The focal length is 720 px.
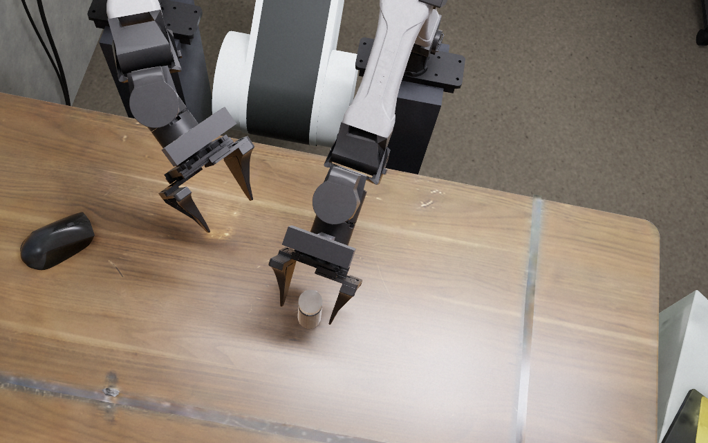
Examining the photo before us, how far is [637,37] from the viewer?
8.332 ft

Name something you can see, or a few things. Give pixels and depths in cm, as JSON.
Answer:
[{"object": "black computer mouse", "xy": [67, 241], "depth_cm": 113.4}]

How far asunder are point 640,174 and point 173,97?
184.4 cm

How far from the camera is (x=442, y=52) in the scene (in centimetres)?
134.6

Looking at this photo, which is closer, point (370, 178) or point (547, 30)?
point (370, 178)

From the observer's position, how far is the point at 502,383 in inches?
44.22

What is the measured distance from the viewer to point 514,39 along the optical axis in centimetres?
249.5

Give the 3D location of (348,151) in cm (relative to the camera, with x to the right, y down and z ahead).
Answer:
(-0.7, -9.5, 98.0)

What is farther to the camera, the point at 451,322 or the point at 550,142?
the point at 550,142

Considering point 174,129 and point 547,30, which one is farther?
point 547,30

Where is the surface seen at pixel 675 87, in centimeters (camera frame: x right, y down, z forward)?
(110.0, -45.7, 246.3)

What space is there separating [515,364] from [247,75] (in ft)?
2.678

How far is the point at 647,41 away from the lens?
8.318ft

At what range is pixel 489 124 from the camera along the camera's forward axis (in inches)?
92.40

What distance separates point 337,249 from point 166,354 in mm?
365

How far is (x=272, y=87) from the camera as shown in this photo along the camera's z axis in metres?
1.526

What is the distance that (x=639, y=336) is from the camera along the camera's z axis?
1.171 meters

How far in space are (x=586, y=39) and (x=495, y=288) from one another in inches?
64.23
